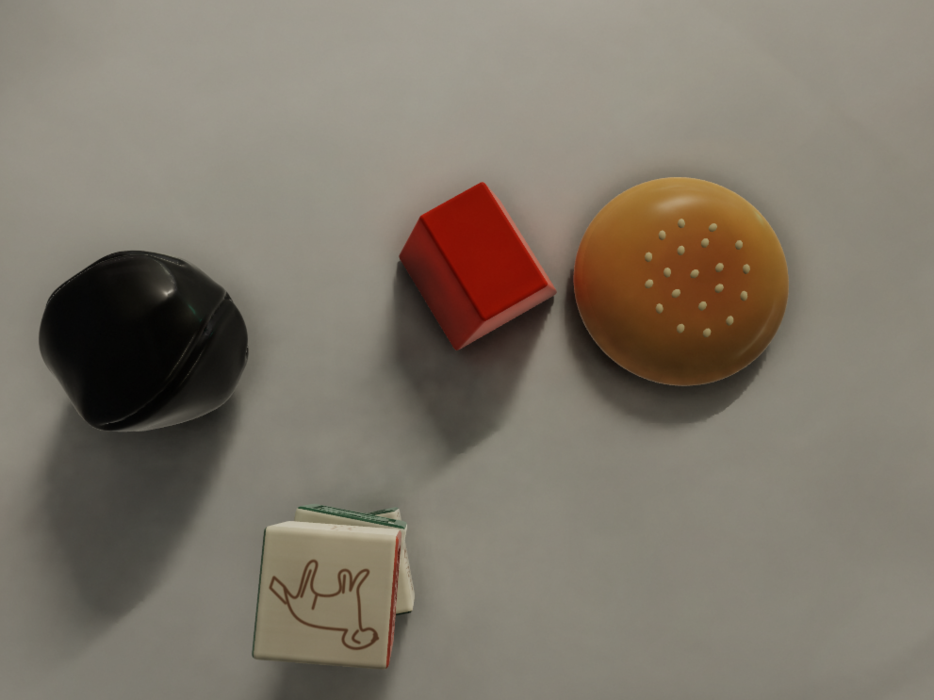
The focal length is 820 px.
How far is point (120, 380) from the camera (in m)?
0.23
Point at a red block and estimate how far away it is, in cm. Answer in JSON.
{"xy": [467, 261], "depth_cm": 25.5}
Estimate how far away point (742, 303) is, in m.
0.27
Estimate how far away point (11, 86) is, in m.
0.30
